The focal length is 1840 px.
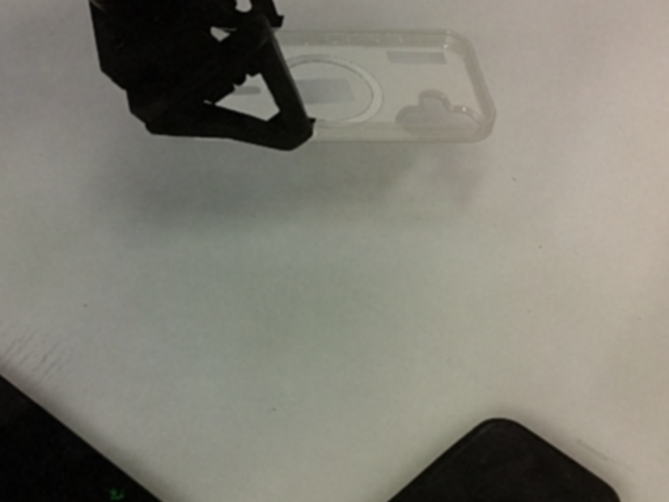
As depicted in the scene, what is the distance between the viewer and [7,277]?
862mm

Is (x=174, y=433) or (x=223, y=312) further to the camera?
(x=223, y=312)

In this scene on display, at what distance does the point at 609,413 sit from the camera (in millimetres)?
858

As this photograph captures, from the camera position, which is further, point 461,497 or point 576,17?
point 576,17

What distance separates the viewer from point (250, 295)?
87.8 cm

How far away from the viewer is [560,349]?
2.898 ft

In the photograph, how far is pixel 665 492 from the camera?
82.9cm

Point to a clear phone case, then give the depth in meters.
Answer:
[322, 64], 0.886 meters

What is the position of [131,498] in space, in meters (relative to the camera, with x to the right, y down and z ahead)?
(-0.085, 0.103, 0.767)

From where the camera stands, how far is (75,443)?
78.4 cm

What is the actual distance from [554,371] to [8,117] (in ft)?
1.009

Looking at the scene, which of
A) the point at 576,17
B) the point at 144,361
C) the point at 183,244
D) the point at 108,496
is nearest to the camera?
the point at 108,496

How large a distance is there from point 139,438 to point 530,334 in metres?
0.203

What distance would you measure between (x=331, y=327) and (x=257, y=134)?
107 millimetres

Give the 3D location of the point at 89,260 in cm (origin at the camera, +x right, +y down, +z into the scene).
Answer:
(-11.7, 0.4, 87.8)

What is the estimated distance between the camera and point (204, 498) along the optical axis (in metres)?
0.786

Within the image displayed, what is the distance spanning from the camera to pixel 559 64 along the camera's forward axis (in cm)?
104.6

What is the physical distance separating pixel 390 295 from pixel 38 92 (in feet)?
0.724
